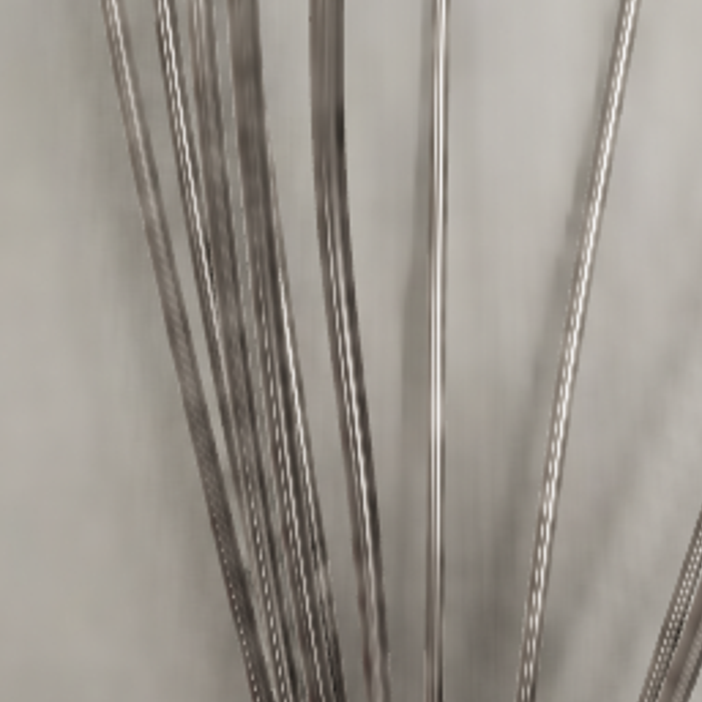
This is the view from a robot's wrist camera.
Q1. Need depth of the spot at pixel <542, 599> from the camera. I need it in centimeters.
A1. 12.7 cm.

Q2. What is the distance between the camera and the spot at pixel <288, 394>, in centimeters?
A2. 8.4 cm.

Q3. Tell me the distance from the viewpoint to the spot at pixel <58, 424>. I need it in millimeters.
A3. 127 mm.

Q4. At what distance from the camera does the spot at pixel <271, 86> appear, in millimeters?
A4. 122 mm.

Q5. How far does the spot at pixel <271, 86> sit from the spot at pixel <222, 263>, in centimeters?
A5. 3.1 cm.

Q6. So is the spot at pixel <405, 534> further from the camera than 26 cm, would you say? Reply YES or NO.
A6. NO.

